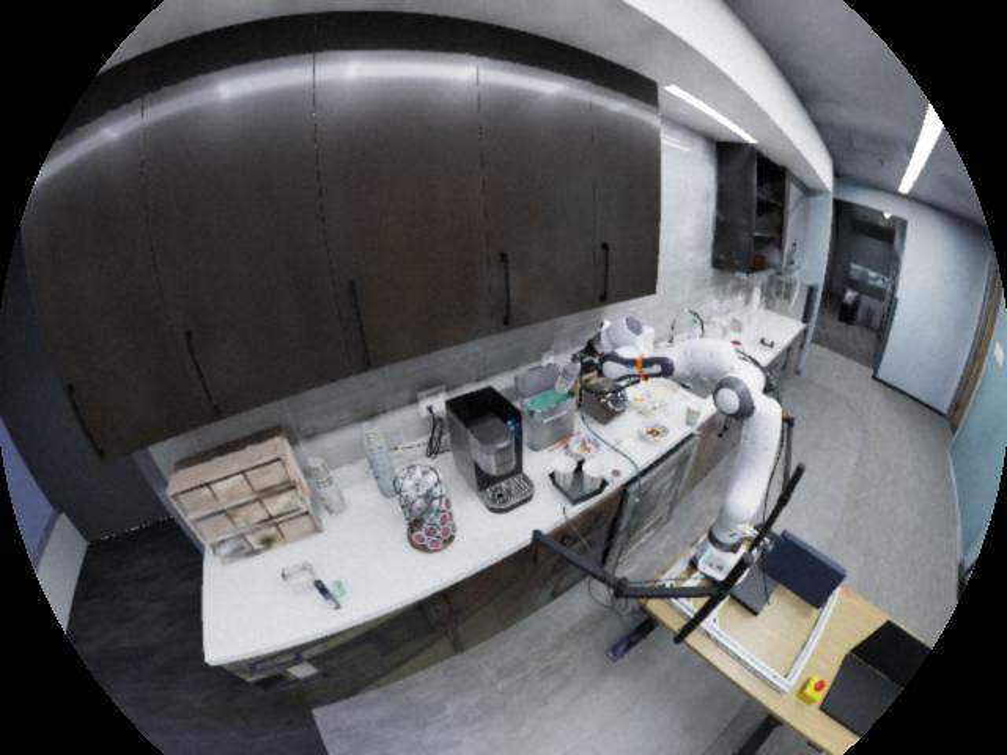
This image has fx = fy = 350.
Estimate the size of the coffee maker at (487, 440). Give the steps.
Actual span: about 36.7 cm
Opposite edges: (479, 389), (495, 484)
Span in the image = sqrt((495 - 479)^2 + (484 - 389)^2) = 96 px
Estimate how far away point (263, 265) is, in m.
0.645
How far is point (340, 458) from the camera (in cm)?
128.3
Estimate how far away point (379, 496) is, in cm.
129.0
